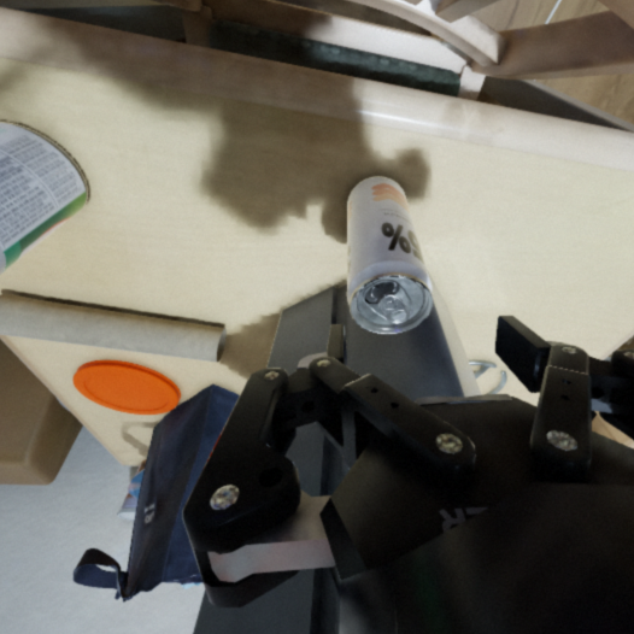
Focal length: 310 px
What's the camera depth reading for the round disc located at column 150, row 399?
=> About 593 mm
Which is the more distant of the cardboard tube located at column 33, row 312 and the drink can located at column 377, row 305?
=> The cardboard tube
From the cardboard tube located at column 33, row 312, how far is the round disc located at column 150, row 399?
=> About 240 mm
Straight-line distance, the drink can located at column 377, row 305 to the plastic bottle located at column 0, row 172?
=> About 278 mm
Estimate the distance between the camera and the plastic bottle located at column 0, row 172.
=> About 244 mm
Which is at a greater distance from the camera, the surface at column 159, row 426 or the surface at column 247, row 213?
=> The surface at column 159, row 426
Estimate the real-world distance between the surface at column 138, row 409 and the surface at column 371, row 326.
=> About 560 mm
